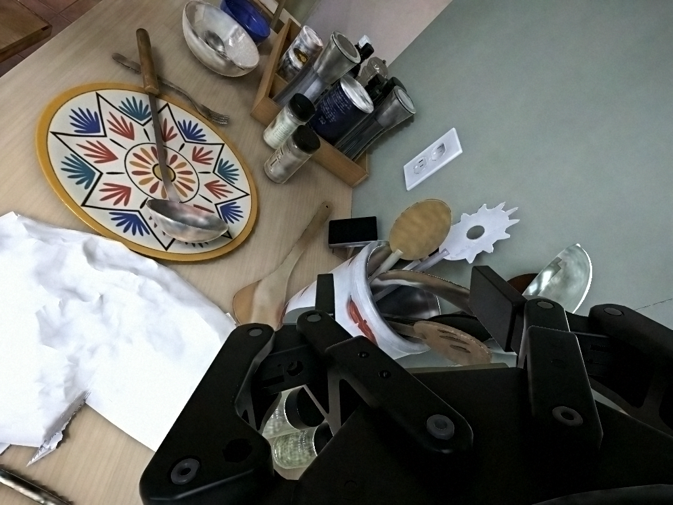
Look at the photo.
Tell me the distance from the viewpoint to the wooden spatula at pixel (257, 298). ~49.5 centimeters.
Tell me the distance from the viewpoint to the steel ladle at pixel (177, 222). ~38.9 centimeters.
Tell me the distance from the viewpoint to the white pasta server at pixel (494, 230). ~41.2 centimeters.
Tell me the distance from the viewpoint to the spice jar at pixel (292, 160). ~59.3 centimeters.
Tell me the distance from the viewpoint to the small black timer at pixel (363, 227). ~65.2 centimeters.
